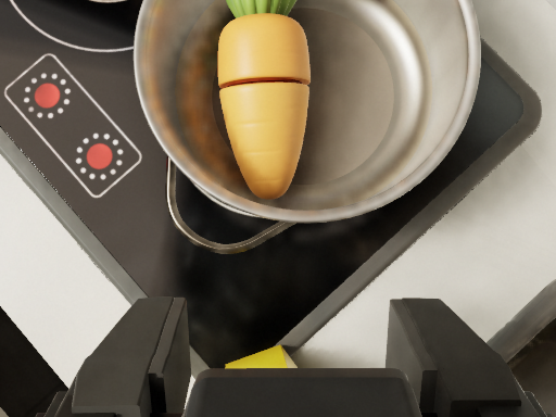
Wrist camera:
Need the farther of the spot at (16, 60) and the carrot at pixel (270, 166) from the camera. -> the spot at (16, 60)
I'd like to know how much farther the spot at (48, 70) is than the spot at (168, 20) from where the camera is. Measure in centimetres. No need to be exact. -> 4 centimeters
Tell me the distance from the viewpoint to the spot at (507, 384). Measure in centimetres. No need to be exact. -> 10 centimeters
Taking 10 centimeters as the threshold, is the spot at (61, 358) beyond it from the camera? (Y/N) -> Y
